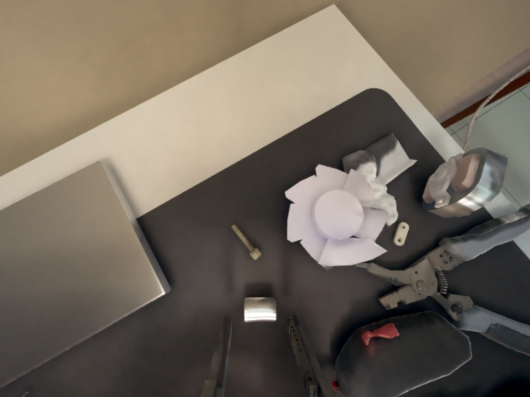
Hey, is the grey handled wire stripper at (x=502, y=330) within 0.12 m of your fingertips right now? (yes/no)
No

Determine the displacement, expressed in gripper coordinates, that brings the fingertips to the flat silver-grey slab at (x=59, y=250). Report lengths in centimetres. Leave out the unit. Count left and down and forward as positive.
(18.6, -5.4, 2.2)

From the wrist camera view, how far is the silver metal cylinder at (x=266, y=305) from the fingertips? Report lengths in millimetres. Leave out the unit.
15

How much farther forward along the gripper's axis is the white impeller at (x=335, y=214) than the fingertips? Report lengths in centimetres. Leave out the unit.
1.6

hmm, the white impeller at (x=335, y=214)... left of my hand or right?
right

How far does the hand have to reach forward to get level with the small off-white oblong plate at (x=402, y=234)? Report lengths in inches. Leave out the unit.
1.5

